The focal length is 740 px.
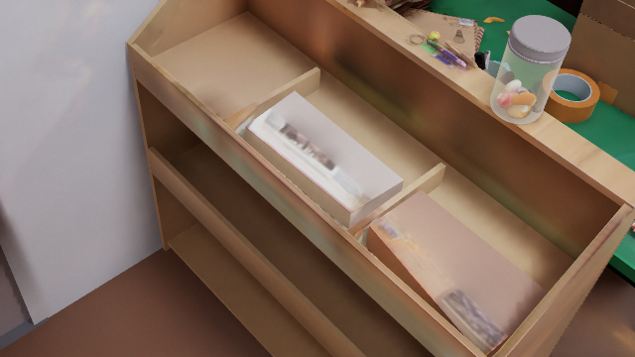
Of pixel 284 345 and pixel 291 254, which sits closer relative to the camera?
pixel 291 254

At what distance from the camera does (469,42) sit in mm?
1542

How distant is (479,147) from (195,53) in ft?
2.099

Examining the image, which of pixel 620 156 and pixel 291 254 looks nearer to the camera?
pixel 620 156

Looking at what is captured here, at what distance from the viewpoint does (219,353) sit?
185.8 cm

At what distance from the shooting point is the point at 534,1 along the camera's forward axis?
1.689 m

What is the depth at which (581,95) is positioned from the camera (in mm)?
1474

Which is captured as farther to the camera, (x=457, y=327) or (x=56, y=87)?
(x=56, y=87)

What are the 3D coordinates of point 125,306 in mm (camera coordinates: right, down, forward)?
(-498, 333, 1927)

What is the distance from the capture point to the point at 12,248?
1.648 meters

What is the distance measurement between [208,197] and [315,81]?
42.8 cm

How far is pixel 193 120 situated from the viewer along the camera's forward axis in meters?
1.448

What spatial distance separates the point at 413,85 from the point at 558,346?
0.935m

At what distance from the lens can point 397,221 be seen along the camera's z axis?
4.094 ft

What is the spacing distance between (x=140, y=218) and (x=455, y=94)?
0.952 m

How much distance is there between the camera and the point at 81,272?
6.145ft

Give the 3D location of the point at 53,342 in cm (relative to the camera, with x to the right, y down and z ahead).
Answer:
(-65.7, 40.8, 184.8)

